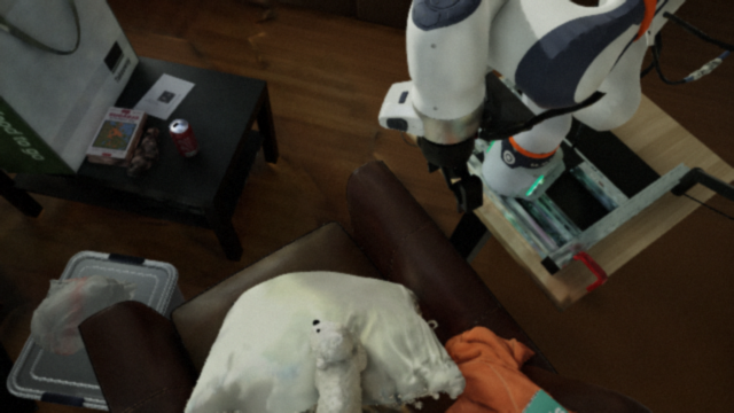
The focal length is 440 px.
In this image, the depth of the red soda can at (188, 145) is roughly 1.38 m.
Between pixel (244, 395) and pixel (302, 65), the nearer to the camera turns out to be pixel (244, 395).
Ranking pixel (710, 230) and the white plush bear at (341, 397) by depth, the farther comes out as pixel (710, 230).
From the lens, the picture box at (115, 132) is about 1.41 m away.
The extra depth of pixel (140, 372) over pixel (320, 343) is 0.20 m.
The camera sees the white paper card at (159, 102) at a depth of 1.54 m.
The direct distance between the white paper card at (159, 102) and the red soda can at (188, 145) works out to 0.29 m.
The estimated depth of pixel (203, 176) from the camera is 1.40 m.
